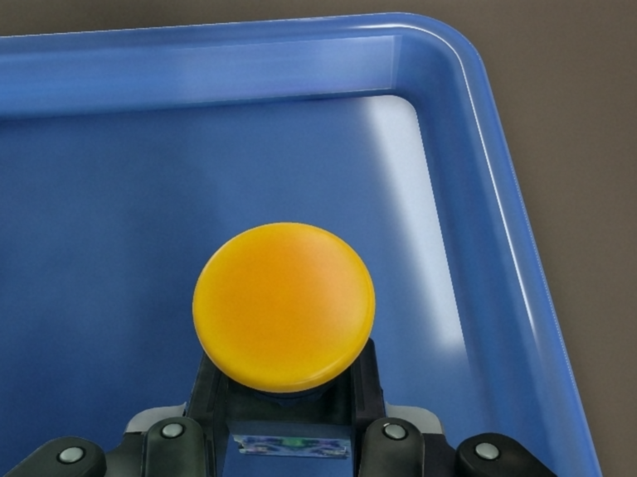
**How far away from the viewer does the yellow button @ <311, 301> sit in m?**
0.136

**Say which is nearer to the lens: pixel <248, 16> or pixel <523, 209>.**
pixel <523, 209>

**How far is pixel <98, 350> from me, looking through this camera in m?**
0.255

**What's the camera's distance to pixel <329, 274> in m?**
0.140

